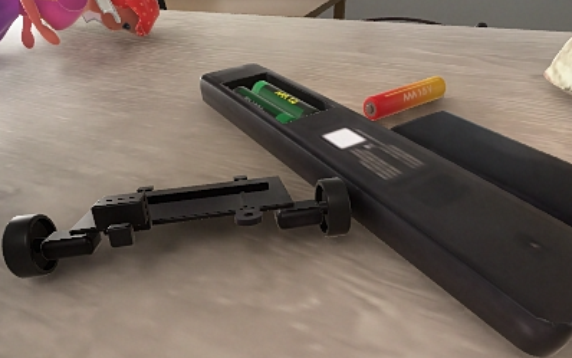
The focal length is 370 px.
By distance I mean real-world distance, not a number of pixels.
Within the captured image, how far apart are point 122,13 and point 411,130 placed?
244 millimetres

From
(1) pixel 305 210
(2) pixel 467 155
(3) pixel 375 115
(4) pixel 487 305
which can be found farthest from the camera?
(3) pixel 375 115

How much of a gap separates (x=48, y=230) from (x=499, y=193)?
12.3cm

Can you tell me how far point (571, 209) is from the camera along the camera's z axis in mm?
104

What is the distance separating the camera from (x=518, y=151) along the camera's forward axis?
0.130 meters

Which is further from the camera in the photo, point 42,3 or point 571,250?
point 42,3

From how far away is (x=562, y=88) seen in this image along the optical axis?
18.3 cm

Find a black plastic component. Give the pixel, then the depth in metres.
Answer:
(23, 250), 0.085 metres

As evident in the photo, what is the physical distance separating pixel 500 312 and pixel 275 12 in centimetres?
177.1

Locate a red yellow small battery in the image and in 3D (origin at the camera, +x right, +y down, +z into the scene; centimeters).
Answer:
(413,97), at (5.6, -3.6, 17.0)

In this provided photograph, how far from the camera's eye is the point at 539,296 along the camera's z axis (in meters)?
0.073

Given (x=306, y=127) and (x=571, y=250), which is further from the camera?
(x=306, y=127)

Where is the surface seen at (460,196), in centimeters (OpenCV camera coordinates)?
(4.6, 0.5, 9.9)

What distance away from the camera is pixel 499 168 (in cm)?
12.1

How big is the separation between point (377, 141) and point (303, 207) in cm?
3.9

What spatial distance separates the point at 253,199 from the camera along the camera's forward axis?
0.104 meters

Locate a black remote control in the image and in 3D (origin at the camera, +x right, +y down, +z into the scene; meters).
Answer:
(490, 263), at (0.044, 0.019, 0.080)

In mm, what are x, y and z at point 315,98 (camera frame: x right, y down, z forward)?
(12, -32, 153)

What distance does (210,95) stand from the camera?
172 millimetres

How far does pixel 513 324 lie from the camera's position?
0.239 feet
